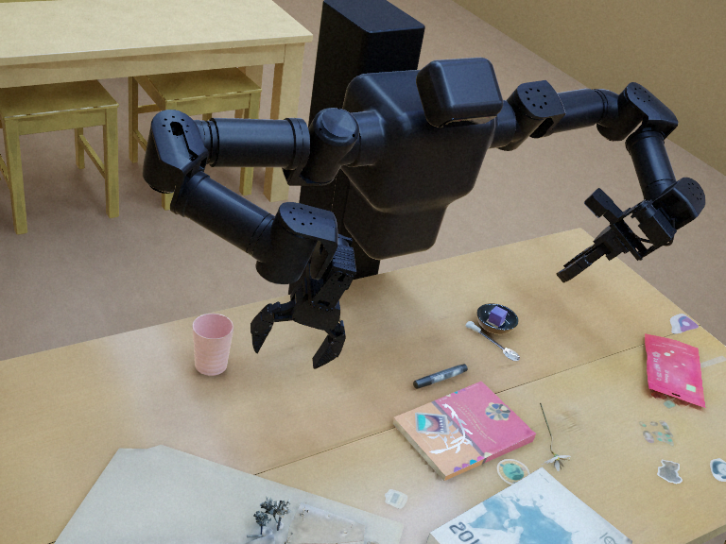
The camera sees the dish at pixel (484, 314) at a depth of 1.98 meters.
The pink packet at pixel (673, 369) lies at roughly 1.92 meters from the camera.
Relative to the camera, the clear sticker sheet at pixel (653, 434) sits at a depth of 1.76 meters.
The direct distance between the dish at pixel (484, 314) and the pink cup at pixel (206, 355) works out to 0.66 meters.
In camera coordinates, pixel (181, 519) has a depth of 1.43 meters.
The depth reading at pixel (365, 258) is 2.07 meters.
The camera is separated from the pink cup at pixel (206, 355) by 1.67 meters.
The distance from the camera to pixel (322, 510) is 1.48 meters.
